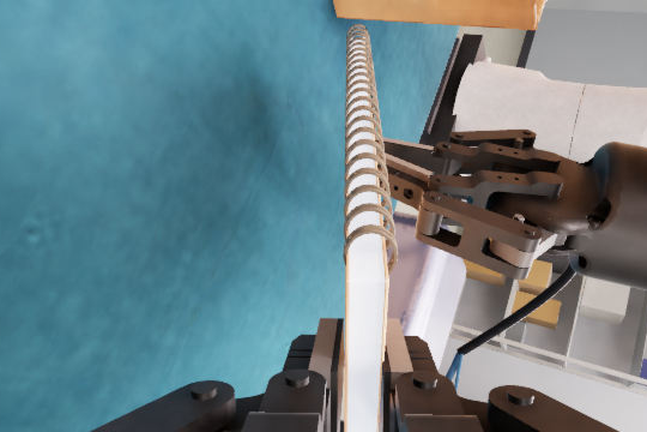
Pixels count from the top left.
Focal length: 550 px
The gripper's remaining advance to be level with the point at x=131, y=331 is twelve centimetres.
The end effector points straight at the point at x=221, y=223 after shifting eight centimetres to the left and one centimetre up.
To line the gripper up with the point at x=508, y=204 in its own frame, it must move two centimetres up.
